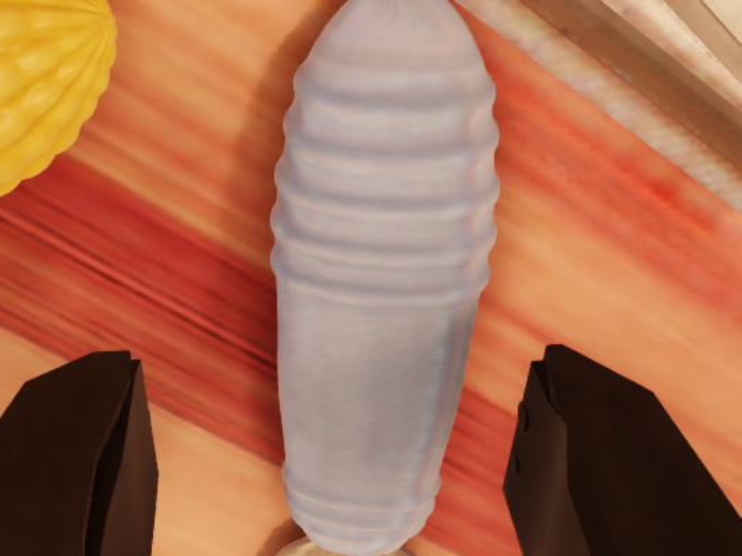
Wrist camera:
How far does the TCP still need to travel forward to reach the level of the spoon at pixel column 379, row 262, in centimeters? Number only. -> 0.7
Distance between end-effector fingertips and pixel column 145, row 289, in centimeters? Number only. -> 3.6
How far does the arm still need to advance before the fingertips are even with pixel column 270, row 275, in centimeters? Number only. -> 2.5
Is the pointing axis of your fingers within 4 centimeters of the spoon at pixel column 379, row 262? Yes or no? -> Yes
